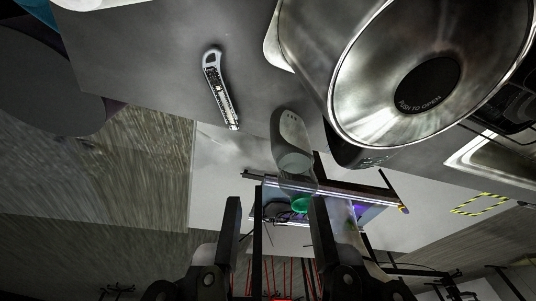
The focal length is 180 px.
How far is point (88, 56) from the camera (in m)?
0.32
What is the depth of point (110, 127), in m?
1.44
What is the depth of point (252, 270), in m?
0.45
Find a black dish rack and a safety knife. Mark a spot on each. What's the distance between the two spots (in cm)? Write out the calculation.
Black dish rack: at (491, 106), depth ≈ 35.1 cm
Safety knife: at (218, 87), depth ≈ 34.1 cm
Offset across the image ≈ 52.0 cm
Depth offset = 35.1 - 34.1 = 1.0 cm
Distance = √(offset across the image² + depth offset²) = √(52.0² + 1.0²) = 52.0 cm
